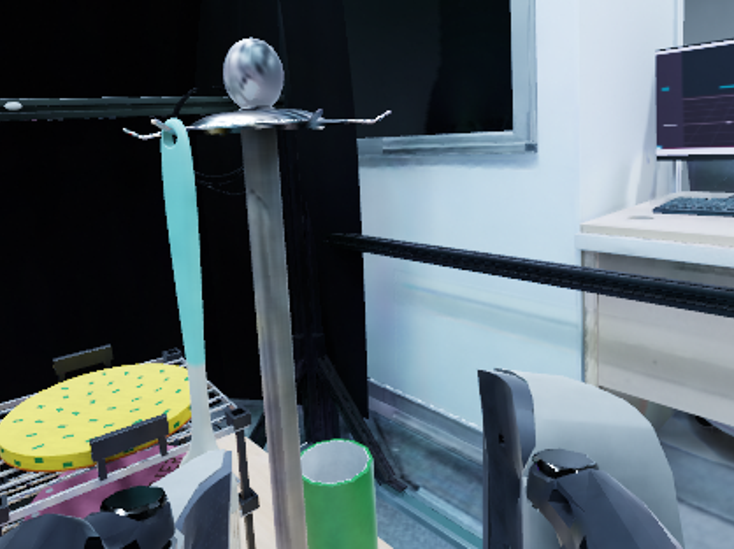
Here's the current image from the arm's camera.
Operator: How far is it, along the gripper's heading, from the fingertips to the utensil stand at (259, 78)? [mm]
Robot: 126mm
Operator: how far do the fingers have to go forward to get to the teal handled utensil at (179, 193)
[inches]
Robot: 3.8in
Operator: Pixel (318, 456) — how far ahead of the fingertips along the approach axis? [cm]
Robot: 36.7cm
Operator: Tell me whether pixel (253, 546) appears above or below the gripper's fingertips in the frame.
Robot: below
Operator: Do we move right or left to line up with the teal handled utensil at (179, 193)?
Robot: left
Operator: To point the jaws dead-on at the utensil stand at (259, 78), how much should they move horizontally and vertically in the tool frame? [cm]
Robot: left: 5.0cm; up: 14.0cm
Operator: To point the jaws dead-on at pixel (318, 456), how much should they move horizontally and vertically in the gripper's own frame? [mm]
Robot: left: 40mm; down: 121mm
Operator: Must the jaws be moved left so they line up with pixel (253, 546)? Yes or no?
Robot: yes
